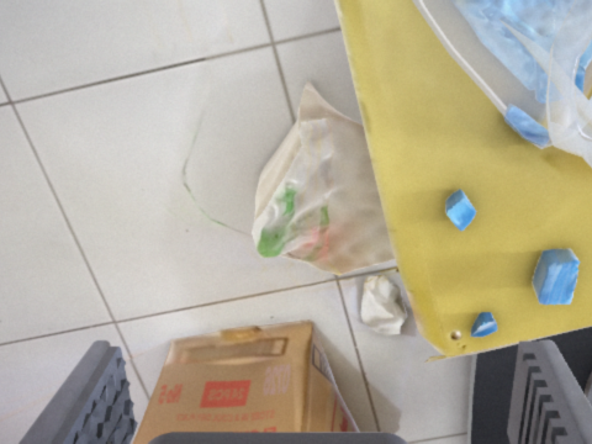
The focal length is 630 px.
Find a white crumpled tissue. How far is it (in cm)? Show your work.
Pixel: (381, 306)
Opposite edges: (361, 305), (404, 305)
Apparent size = 404 - 361 = 43 px
Real size ≈ 5.7 cm
Distance = focal length * real size / apparent size = 630 * 5.7 / 43 = 83.5 cm
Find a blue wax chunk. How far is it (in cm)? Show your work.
Pixel: (456, 204)
Opposite edges: (449, 196), (470, 223)
Apparent size = sqrt((470 - 449)^2 + (223 - 196)^2) = 34 px
Real size ≈ 2.7 cm
Distance = focal length * real size / apparent size = 630 * 2.7 / 34 = 50.0 cm
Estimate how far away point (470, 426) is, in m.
0.87
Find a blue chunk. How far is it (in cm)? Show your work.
Pixel: (561, 283)
Opposite edges: (549, 304), (561, 248)
Apparent size = sqrt((561 - 549)^2 + (304 - 248)^2) = 57 px
Real size ≈ 4.7 cm
Distance = focal length * real size / apparent size = 630 * 4.7 / 57 = 51.9 cm
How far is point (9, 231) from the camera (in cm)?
77.1
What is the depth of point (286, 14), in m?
0.66
